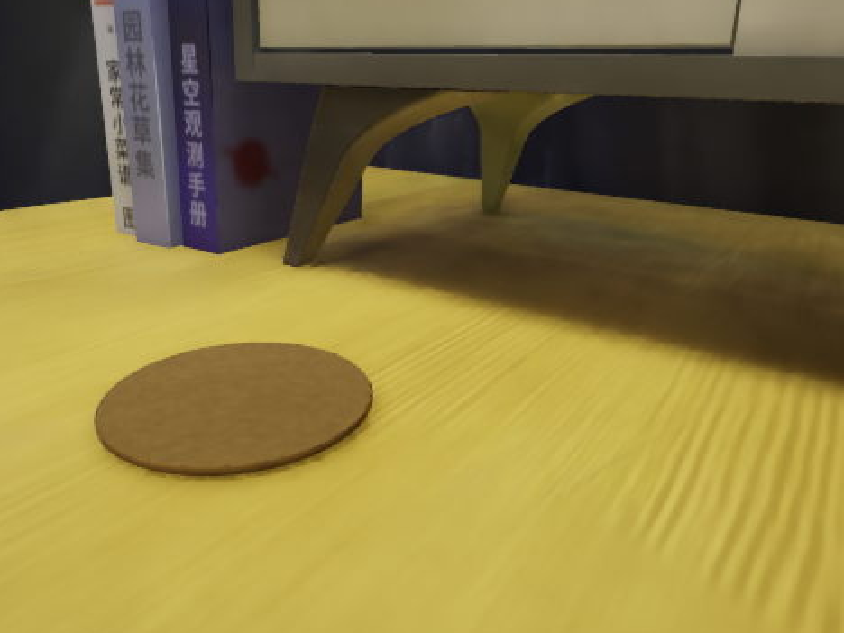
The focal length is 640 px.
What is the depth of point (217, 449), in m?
0.205
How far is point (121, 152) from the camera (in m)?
0.471
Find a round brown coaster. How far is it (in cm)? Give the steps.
Location: (302, 394)
Endpoints: (95, 426), (373, 391)
Apparent size = sqrt((373 - 95)**2 + (426 - 391)**2) = 280 px
True size ~ 9.6 cm
Depth = focal length * true size / apparent size = 640 * 9.6 / 280 = 21.9 cm
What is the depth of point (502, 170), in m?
0.600
